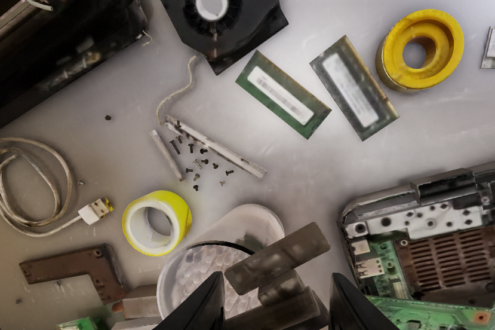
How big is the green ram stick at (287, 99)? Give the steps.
True span ≈ 6.9 cm
Edges: (245, 65), (320, 125)
Span in pixels = √((320 − 245)² + (125 − 65)²) = 96 px
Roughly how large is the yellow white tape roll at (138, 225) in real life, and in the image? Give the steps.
True span ≈ 5.3 cm
Edges: (132, 246), (180, 197)
Span in pixels = √((180 − 132)² + (246 − 197)²) = 69 px
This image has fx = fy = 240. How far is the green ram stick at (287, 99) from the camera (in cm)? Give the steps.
Distance = focal length × true span ÷ span in pixels = 240 × 6.9 ÷ 96 = 17.2 cm
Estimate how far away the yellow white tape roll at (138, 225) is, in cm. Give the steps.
Distance = focal length × true span ÷ span in pixels = 240 × 5.3 ÷ 69 = 18.4 cm
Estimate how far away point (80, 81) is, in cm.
19.6
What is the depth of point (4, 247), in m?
0.242
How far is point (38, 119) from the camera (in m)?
0.208
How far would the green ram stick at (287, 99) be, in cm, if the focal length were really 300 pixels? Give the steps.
Distance = focal length × true span ÷ span in pixels = 300 × 6.9 ÷ 96 = 21.6 cm
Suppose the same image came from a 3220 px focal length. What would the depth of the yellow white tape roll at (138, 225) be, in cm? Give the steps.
Distance = focal length × true span ÷ span in pixels = 3220 × 5.3 ÷ 69 = 247.3 cm
